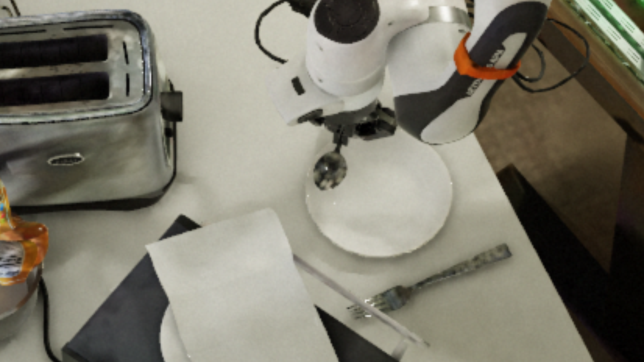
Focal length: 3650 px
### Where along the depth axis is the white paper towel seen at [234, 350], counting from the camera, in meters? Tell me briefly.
3.91 m, roughly.

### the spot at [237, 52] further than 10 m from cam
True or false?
false

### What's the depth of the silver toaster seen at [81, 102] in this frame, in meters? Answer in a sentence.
It's roughly 4.10 m from the lens.

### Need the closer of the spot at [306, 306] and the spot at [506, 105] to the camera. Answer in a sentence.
The spot at [306, 306] is nearer.

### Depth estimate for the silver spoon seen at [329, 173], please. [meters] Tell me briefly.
Roughly 4.21 m.

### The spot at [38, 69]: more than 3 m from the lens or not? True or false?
true

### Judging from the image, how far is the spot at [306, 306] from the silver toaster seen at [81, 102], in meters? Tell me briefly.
Around 0.38 m.

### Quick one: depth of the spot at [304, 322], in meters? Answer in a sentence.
Its depth is about 3.93 m.

